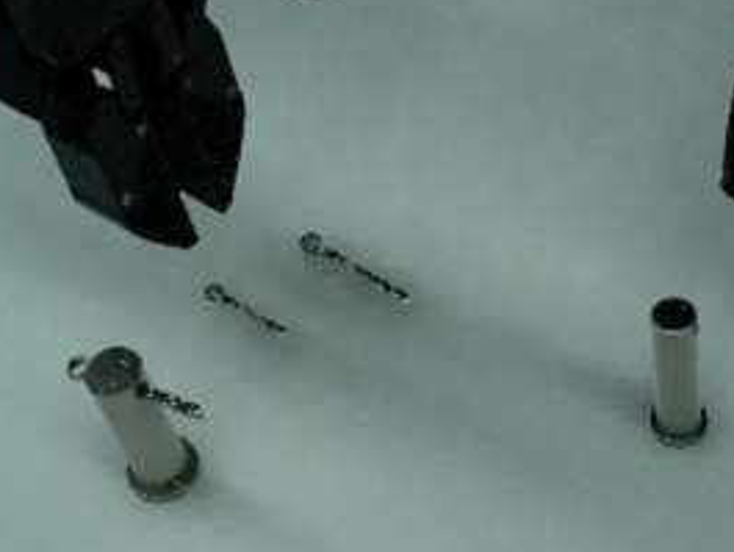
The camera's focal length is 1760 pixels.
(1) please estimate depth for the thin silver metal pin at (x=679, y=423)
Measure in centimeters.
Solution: 57.3
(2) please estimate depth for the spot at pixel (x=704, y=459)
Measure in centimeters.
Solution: 57.9
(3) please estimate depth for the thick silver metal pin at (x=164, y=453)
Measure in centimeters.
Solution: 58.6
